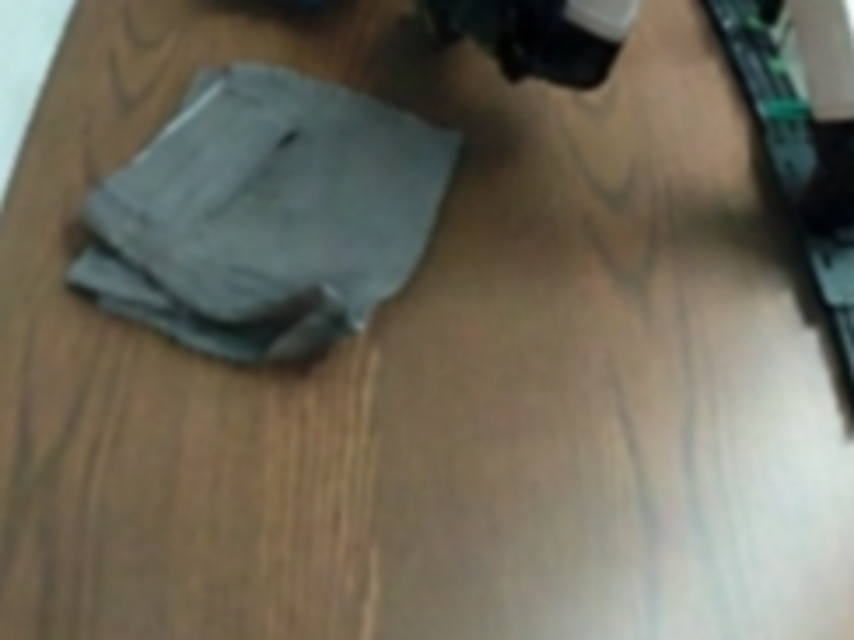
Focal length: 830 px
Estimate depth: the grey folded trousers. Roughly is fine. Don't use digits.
sixty-nine centimetres

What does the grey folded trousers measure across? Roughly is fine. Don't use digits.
twenty-seven centimetres

